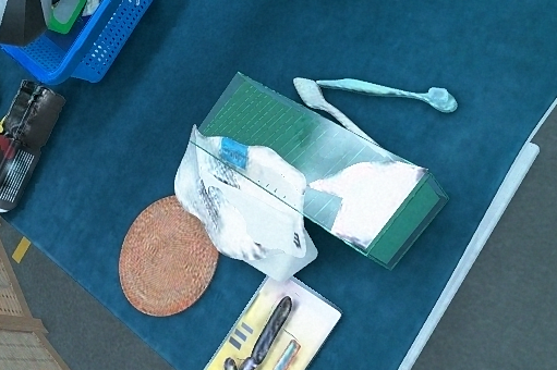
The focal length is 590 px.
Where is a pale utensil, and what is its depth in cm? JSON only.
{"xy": [434, 97], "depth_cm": 61.9}
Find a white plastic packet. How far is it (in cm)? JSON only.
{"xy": [279, 256], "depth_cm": 62.9}
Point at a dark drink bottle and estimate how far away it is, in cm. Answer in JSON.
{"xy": [1, 180], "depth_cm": 88.7}
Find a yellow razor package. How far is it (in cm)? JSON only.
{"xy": [268, 349], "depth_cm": 64.2}
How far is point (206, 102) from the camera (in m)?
0.793
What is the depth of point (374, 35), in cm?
69.2
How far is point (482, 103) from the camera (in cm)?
61.1
